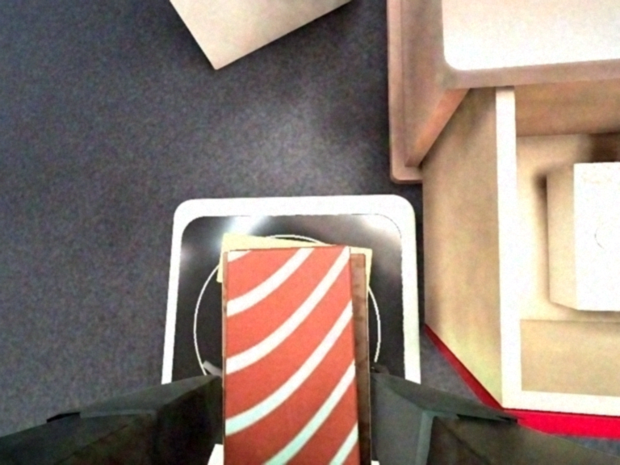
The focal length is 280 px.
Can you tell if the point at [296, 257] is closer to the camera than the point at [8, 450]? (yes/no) no
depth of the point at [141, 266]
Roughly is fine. approx. 20 centimeters
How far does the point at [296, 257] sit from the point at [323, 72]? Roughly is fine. approx. 19 centimeters
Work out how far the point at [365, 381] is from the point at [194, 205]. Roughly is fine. approx. 14 centimeters
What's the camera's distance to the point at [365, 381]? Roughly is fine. approx. 7 centimeters
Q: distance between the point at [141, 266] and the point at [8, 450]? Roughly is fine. approx. 19 centimeters
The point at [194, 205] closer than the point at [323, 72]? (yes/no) yes
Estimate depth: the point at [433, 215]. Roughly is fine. approx. 15 centimeters
